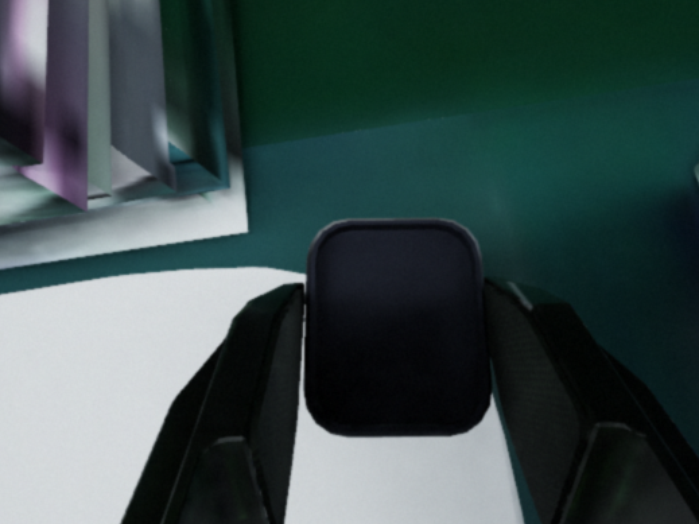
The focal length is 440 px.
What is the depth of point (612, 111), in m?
0.167
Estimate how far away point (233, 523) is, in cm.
6.4
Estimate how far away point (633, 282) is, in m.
0.154
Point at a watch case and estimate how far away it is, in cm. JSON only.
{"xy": [383, 276], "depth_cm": 10.3}
